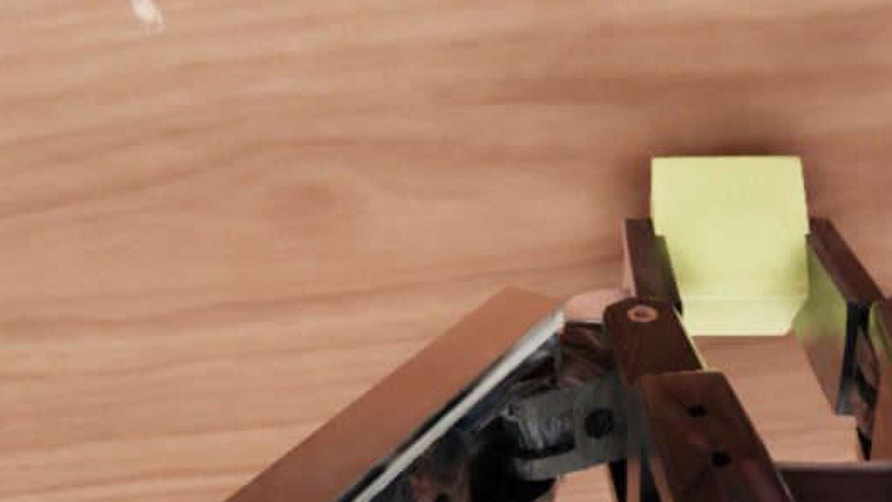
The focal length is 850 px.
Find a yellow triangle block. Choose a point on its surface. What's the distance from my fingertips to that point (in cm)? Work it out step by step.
Where the fingertips would meet: at (721, 261), depth ≈ 17.3 cm
Yellow triangle block: at (763, 209), depth ≈ 16.2 cm
Forward = object depth − fingertip depth = 16.2 − 17.3 = -1.1 cm
Right of the fingertips ≈ 0.6 cm
Down from the fingertips ≈ -1.1 cm
Distance = √(forward² + right² + down²) = √((-1.1)² + 0.6² + (-1.1)²) = 1.7 cm
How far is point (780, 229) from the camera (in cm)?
16.0
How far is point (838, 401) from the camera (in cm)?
14.0
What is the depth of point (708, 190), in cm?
16.4
